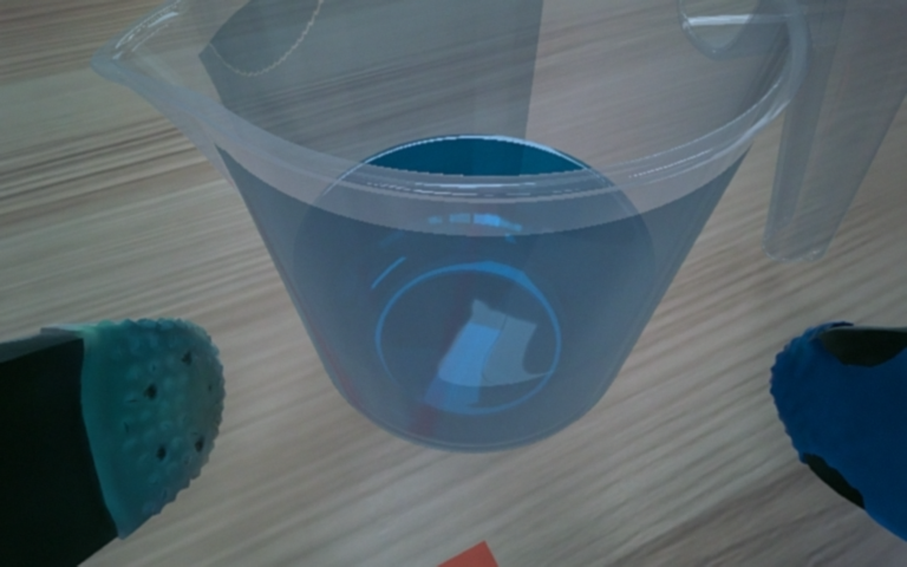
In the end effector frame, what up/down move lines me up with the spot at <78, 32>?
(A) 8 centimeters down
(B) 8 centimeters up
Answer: B
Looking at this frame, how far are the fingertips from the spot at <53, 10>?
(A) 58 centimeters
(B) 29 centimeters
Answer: B
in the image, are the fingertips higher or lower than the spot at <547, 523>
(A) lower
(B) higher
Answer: B
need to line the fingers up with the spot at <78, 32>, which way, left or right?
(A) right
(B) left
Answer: B
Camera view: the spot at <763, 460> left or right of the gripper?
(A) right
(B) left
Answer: A
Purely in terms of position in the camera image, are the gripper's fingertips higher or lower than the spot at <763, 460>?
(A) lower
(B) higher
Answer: B
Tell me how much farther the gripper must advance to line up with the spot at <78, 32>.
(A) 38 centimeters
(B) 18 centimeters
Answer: B
